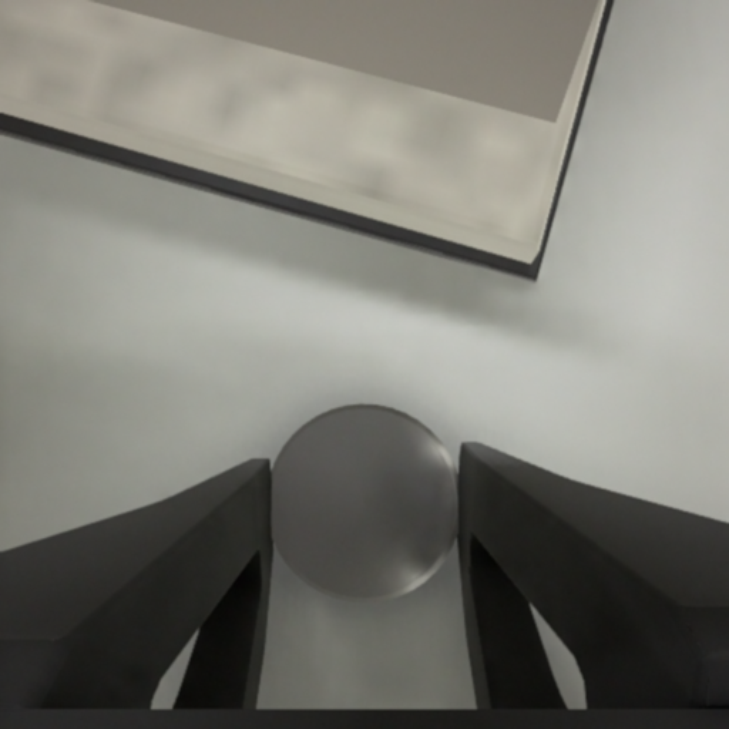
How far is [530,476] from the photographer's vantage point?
3.49 inches

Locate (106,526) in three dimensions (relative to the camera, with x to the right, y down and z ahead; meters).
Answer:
(-0.023, 0.014, 0.077)

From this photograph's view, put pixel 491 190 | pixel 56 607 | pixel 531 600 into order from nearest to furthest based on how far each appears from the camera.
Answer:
pixel 56 607 → pixel 531 600 → pixel 491 190

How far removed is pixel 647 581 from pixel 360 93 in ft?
0.319

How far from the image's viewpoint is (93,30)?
0.435 ft

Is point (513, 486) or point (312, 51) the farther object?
point (312, 51)

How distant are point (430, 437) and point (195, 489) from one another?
0.039m

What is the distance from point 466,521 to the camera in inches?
4.44

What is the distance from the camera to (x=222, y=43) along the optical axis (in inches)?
5.19

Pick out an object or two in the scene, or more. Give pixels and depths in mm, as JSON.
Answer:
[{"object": "metal disc", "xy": [389, 511], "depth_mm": 122}]

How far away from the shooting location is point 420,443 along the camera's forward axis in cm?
12.3

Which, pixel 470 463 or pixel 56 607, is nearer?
pixel 56 607

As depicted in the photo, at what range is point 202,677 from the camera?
10.2 centimetres

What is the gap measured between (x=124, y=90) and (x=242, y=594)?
0.077 m

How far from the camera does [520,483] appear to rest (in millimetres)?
84

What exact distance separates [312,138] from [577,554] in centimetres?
8.5

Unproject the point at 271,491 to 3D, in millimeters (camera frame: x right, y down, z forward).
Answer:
(-13, 18, 122)

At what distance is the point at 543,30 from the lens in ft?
0.344
